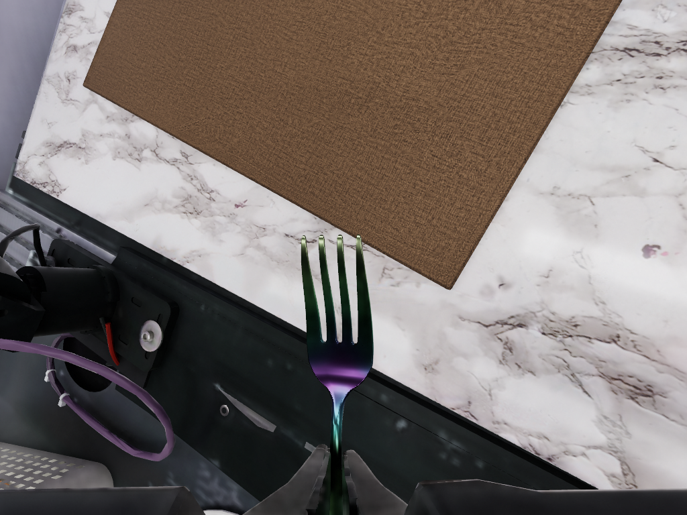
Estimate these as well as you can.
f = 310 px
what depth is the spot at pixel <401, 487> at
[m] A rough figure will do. 0.22 m
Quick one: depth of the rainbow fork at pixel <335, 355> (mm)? 120 mm
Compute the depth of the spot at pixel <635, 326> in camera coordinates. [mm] 182 mm
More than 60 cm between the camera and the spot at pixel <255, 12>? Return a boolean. false
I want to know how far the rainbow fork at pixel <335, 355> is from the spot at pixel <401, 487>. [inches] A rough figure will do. 7 in
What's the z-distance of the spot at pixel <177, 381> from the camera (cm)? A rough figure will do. 30 cm
